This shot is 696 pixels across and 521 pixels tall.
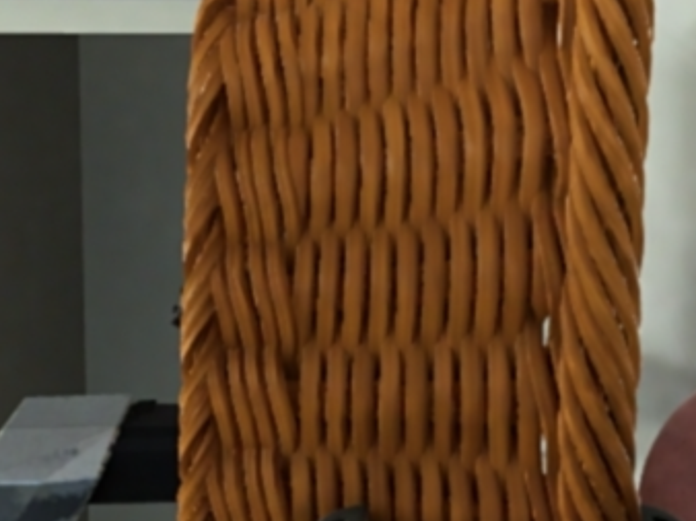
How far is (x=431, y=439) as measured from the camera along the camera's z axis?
0.544 ft

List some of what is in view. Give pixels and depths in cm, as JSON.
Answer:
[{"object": "orange-brown wicker basket", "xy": [416, 101], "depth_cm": 16.3}]

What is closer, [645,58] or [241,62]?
[645,58]

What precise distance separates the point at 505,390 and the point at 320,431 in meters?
0.040

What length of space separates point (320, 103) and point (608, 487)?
0.299ft

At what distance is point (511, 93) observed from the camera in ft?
0.511

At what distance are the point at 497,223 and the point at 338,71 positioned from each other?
0.143ft

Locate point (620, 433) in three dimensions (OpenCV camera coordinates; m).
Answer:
(0.048, 0.030, 0.146)

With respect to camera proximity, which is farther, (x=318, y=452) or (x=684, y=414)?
(x=684, y=414)

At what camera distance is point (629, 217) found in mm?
143

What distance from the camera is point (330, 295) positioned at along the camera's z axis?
0.550 ft

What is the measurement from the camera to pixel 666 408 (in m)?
0.374

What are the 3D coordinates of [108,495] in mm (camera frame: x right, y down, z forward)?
(-132, 131, 503)

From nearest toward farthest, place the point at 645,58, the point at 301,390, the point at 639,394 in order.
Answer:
1. the point at 645,58
2. the point at 301,390
3. the point at 639,394

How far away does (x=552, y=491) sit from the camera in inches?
6.05

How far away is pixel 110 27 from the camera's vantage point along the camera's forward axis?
5.883 feet

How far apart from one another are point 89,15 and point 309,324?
1674 millimetres

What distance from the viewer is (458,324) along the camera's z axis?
0.525ft
